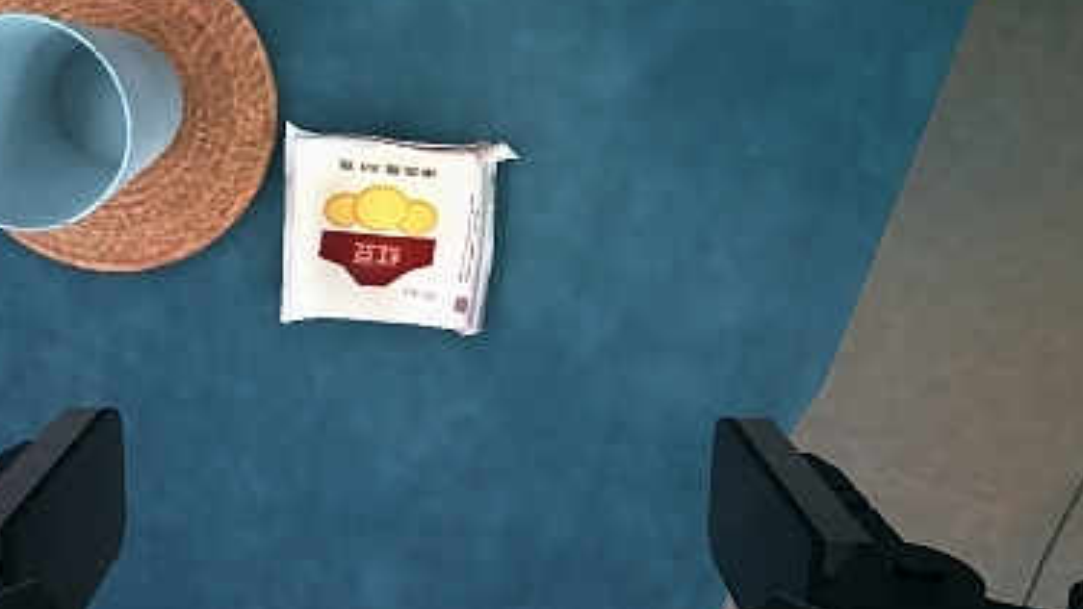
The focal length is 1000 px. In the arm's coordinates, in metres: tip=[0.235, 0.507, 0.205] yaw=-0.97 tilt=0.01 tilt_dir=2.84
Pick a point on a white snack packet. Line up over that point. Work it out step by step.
White snack packet: at (425, 220)
Going straight down, the gripper lands at: (433, 166)
Offset right in the image ≈ -0.003 m
Offset up in the image ≈ -0.025 m
Image right, in the arm's axes = (cos(yaw), sin(yaw)) = (cos(-0.97), sin(-0.97)) = (0.565, -0.825)
Image up, in the arm's axes = (-sin(yaw), cos(yaw)) = (0.825, 0.565)
Move = offset right · image right + offset up · image up = -0.003 · (0.565, -0.825) + (-0.025) · (0.825, 0.565) = (-0.022, -0.012) m
New position = tip + move = (0.235, 0.507) + (-0.022, -0.012) = (0.213, 0.495) m
Length of the move = √((-0.022)² + (-0.012)²) = 0.025 m
Lined up already (within 0.02 m)? 0.025 ≥ 0.02, so no
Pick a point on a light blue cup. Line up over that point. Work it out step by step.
Light blue cup: at (41, 99)
Going straight down, the gripper lands at: (433, 166)
Offset right in the image ≈ -0.174 m
Offset up in the image ≈ 0.026 m
Image right, in the arm's axes = (cos(yaw), sin(yaw)) = (cos(-0.97), sin(-0.97)) = (0.565, -0.825)
Image up, in the arm's axes = (-sin(yaw), cos(yaw)) = (0.825, 0.565)
Move = offset right · image right + offset up · image up = -0.174 · (0.565, -0.825) + 0.026 · (0.825, 0.565) = (-0.077, 0.158) m
New position = tip + move = (0.235, 0.507) + (-0.077, 0.158) = (0.158, 0.665) m
Length of the move = √((-0.077)² + 0.158²) = 0.176 m
Lined up already (within 0.02 m)? 0.176 ≥ 0.02, so no
